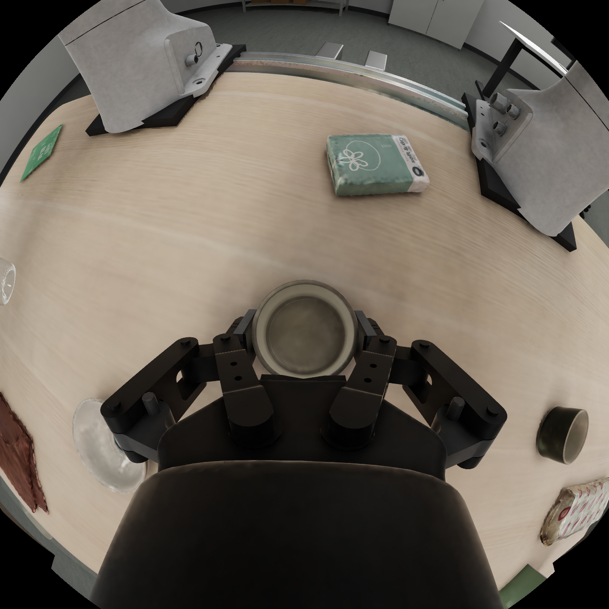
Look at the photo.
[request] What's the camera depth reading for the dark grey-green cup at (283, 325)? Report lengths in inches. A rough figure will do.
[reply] approx. 6 inches
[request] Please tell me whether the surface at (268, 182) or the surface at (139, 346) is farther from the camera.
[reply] the surface at (268, 182)
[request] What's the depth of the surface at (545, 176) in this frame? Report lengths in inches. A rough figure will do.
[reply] approx. 5 inches
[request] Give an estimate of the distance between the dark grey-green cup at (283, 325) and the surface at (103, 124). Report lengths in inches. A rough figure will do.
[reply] approx. 13 inches
